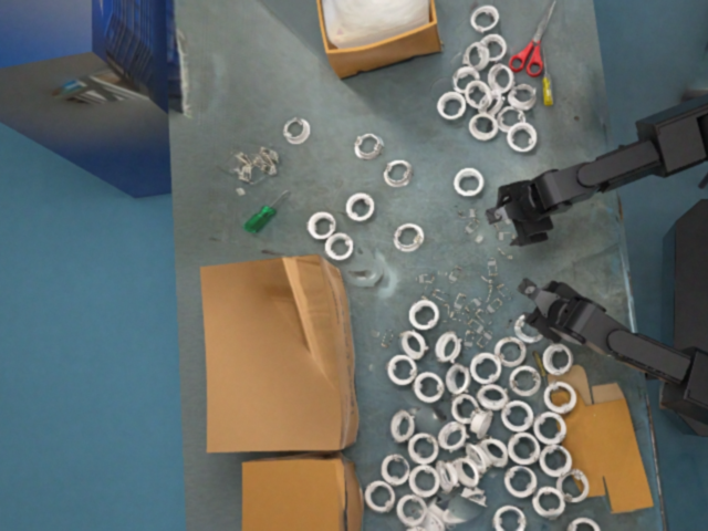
The spot at (178, 100) and the white housing seen at (549, 354): distance (m)? A rough figure will do. It's about 1.0m.
For this image, determine the depth of the white housing seen at (549, 354). (in m) A rough figure will do. 1.7m or so.
Tell me the distance between the camera and the spot at (178, 100). (in m) A rough figure will do. Estimated at 2.0m.
Estimate the distance between the camera and the brown cardboard box seen at (289, 308). (in m) A rough figure will do. About 1.6m.
Is the spot at (312, 95) less than 0.95m out from the lens? No.
